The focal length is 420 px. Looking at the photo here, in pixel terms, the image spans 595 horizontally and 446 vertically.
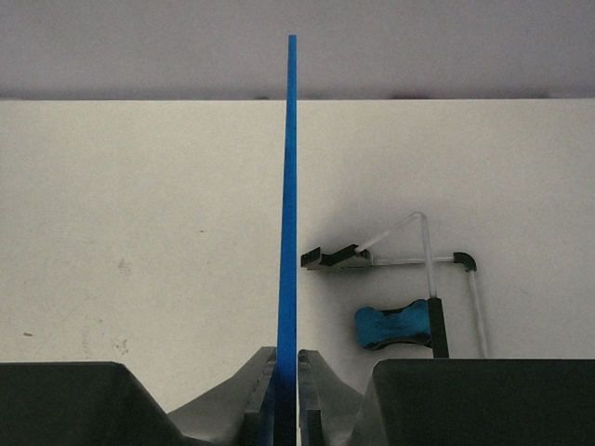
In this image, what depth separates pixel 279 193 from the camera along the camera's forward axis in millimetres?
505

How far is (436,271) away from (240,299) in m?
0.21

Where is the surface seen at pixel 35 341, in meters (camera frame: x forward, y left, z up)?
(0.476, 0.299, -0.135)

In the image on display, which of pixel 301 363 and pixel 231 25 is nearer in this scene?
pixel 301 363

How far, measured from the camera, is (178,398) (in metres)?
0.42

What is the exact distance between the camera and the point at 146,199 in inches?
21.29

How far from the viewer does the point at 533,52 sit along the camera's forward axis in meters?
0.46

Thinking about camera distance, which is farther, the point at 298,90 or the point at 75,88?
the point at 75,88

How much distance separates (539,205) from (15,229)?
643 millimetres

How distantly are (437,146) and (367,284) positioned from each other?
0.624 ft

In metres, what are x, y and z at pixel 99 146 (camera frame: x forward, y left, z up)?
(0.602, 0.286, 0.111)

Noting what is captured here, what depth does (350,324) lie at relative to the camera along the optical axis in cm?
41.7

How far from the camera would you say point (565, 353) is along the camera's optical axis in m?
0.37

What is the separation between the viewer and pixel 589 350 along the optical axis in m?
0.37

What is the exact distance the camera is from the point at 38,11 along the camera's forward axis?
527 millimetres

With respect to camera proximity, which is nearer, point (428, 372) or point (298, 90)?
point (428, 372)

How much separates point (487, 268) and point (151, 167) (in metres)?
0.43

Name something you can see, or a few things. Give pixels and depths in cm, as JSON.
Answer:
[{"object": "whiteboard", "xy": [287, 356], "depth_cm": 11.5}]
